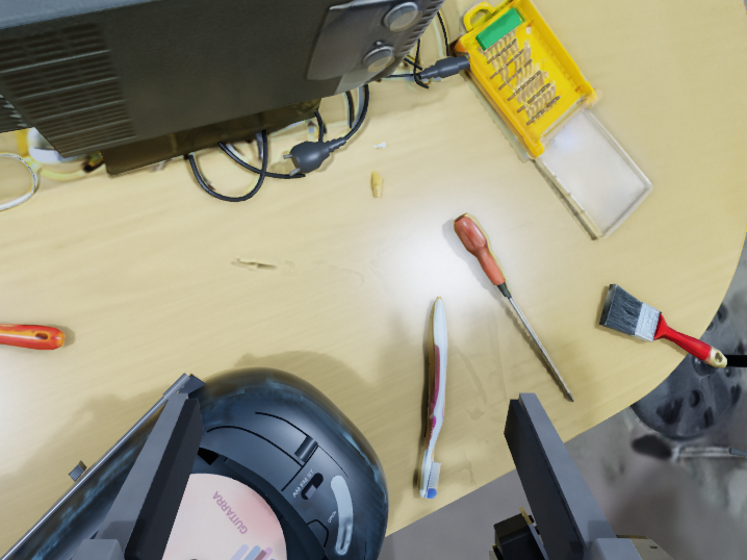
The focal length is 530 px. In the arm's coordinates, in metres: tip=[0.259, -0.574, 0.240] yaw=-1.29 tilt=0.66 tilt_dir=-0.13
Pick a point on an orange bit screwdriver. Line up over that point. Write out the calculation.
Orange bit screwdriver: pixel (16, 337)
Where the gripper would land: (247, 370)
Error right in the picture ≈ -0.165 m
Error up in the picture ≈ 0.024 m
Picture right, in the arm's axes = (cos(yaw), sin(yaw)) = (cos(-1.29), sin(-1.29)) = (0.277, -0.961)
Picture up, in the arm's axes = (-sin(yaw), cos(yaw)) = (0.961, 0.277)
Move = error right × picture right + error up × picture up = -0.165 × (0.277, -0.961) + 0.024 × (0.961, 0.277) = (-0.023, 0.165) m
Goal = tip + move = (0.259, -0.574) + (-0.023, 0.165) = (0.236, -0.409) m
Distance to move = √((-0.023)² + 0.165²) = 0.167 m
Lined up before the move (within 0.02 m)? 0.167 ≥ 0.02, so no
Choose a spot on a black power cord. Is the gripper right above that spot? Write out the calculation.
Black power cord: pixel (190, 158)
Where the gripper would land: (247, 370)
Error right in the picture ≈ -0.041 m
Error up in the picture ≈ 0.180 m
Picture right, in the arm's axes = (cos(yaw), sin(yaw)) = (cos(-1.29), sin(-1.29)) = (0.277, -0.961)
Picture up, in the arm's axes = (-sin(yaw), cos(yaw)) = (0.961, 0.277)
Move = error right × picture right + error up × picture up = -0.041 × (0.277, -0.961) + 0.180 × (0.961, 0.277) = (0.162, 0.089) m
Goal = tip + move = (0.259, -0.574) + (0.162, 0.089) = (0.421, -0.485) m
Distance to move = √(0.162² + 0.089²) = 0.185 m
Lined up (within 0.02 m)? 0.185 ≥ 0.02, so no
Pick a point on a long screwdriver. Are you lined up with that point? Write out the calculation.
Long screwdriver: pixel (495, 273)
Where the gripper would land: (247, 370)
Error right in the picture ≈ 0.254 m
Error up in the picture ≈ 0.089 m
Picture right, in the arm's axes = (cos(yaw), sin(yaw)) = (cos(-1.29), sin(-1.29)) = (0.277, -0.961)
Picture up, in the arm's axes = (-sin(yaw), cos(yaw)) = (0.961, 0.277)
Move = error right × picture right + error up × picture up = 0.254 × (0.277, -0.961) + 0.089 × (0.961, 0.277) = (0.156, -0.219) m
Goal = tip + move = (0.259, -0.574) + (0.156, -0.219) = (0.415, -0.793) m
Distance to move = √(0.156² + (-0.219)²) = 0.269 m
Lined up (within 0.02 m)? 0.269 ≥ 0.02, so no
